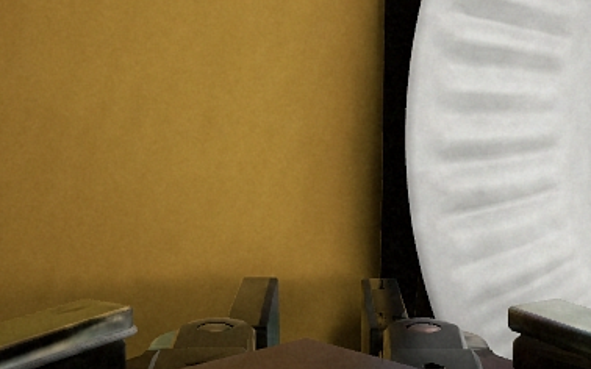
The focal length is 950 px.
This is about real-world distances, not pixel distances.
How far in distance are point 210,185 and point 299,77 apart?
0.03m

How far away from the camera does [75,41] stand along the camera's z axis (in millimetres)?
191

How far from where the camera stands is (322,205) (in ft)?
0.64

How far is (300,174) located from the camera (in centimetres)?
19.3

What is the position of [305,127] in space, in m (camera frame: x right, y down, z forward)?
(0.002, -0.012, 0.192)

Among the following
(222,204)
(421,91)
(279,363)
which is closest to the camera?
(279,363)

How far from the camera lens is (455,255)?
0.579ft

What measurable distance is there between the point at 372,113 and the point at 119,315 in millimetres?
75

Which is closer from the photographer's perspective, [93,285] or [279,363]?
[279,363]

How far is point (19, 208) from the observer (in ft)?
0.64

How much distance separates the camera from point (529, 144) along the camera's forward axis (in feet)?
0.59

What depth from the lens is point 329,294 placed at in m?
0.20

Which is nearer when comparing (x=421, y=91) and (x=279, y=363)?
(x=279, y=363)

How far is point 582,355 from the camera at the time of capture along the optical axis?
126 millimetres

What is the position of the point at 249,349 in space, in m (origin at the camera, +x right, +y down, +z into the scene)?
(-0.006, 0.023, 0.132)

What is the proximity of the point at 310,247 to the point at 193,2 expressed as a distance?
0.06 meters

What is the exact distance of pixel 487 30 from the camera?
0.567ft

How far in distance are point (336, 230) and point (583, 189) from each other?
0.165 ft

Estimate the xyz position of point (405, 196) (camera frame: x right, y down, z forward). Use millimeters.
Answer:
(22, 2, 188)

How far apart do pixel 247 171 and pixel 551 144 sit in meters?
0.06

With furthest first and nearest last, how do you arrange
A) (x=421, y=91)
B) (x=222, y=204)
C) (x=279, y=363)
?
(x=222, y=204) → (x=421, y=91) → (x=279, y=363)

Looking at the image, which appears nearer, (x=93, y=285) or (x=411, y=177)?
(x=411, y=177)
